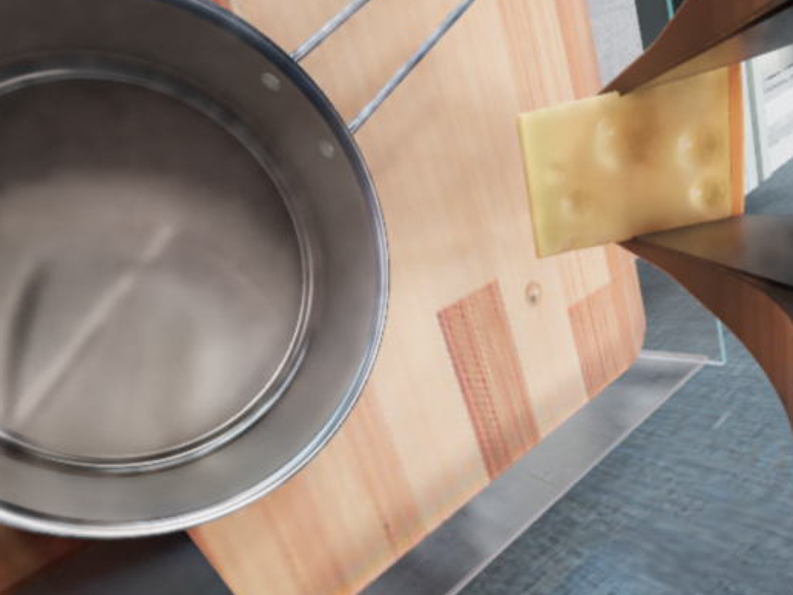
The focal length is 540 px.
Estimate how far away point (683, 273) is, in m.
0.121
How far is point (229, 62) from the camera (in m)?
0.111
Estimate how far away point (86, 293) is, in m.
0.115
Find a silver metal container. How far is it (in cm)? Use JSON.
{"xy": [69, 338], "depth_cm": 11.4}
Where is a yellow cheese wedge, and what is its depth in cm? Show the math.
Location: (631, 146)
Edge pixels: (526, 185), (743, 138)
Apparent span = √((743 - 526)² + (185 - 138)²) = 222 px
Actual span ≈ 5.7 cm
Distance = focal length · actual span / apparent span = 540 · 5.7 / 222 = 13.9 cm
